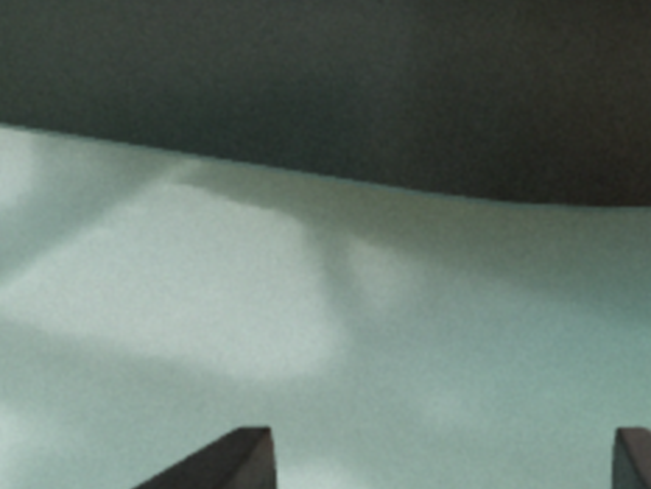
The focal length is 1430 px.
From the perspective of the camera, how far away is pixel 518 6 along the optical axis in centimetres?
9.7

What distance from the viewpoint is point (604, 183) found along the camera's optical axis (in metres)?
0.101

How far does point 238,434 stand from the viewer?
113 mm

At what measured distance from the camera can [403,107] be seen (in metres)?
0.103

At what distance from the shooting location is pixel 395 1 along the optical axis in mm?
100

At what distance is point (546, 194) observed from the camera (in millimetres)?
102

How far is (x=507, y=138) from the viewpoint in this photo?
0.101m

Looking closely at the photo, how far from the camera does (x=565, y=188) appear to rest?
0.101 m

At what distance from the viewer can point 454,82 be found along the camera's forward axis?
101 millimetres

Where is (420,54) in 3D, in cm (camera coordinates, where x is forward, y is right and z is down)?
(10.1, 0.7, -1.3)
